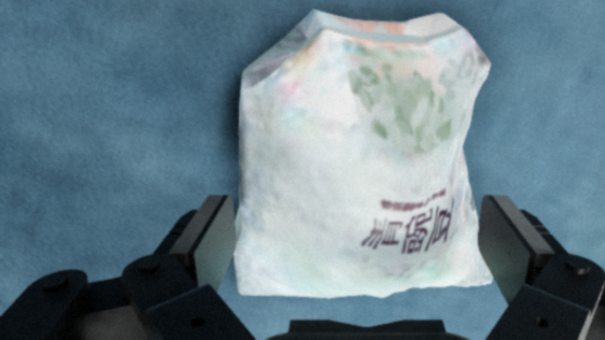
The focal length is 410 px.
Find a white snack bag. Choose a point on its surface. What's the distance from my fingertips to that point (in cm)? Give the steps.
Where the fingertips would meet: pixel (356, 211), depth: about 14.9 cm
White snack bag: pixel (354, 110), depth: about 13.0 cm
Forward = object depth - fingertip depth = 13.0 - 14.9 = -1.9 cm
Right of the fingertips: about -0.1 cm
Down from the fingertips: about -3.5 cm
Straight-line distance = sqrt(forward^2 + right^2 + down^2) = sqrt((-1.9)^2 + (-0.1)^2 + (-3.5)^2) = 4.0 cm
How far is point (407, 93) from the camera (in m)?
0.131
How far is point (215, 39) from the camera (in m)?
0.165
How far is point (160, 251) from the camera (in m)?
0.113
